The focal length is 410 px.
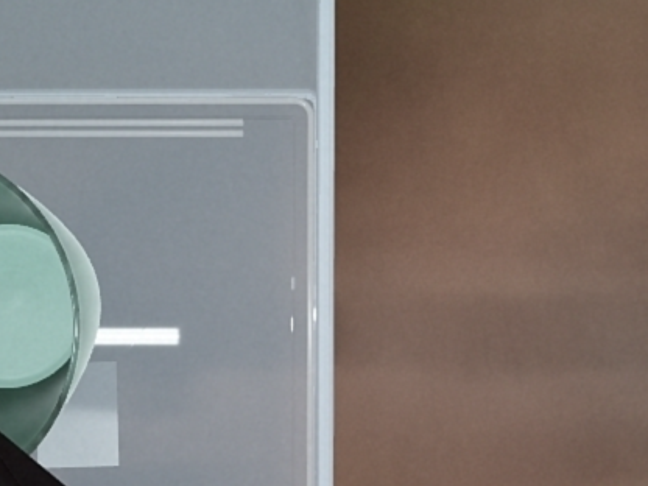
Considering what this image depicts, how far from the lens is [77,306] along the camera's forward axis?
0.14 metres

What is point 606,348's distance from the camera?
226 mm

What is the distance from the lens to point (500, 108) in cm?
22.6

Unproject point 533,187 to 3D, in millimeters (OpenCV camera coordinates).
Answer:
(118, -32, 226)

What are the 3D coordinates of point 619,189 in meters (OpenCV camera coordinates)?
(0.166, -0.031, 0.226)

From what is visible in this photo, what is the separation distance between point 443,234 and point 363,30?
0.401ft

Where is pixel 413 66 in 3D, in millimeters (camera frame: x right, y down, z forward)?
(51, -100, 226)

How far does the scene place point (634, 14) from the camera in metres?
0.23

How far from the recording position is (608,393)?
22.5 cm

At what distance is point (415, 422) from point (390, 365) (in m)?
0.03

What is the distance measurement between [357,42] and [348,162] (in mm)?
68

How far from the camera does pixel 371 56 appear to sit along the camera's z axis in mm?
226

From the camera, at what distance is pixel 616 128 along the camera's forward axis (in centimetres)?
22.6

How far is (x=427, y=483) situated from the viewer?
0.23 m

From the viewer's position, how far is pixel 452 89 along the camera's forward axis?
22.6cm
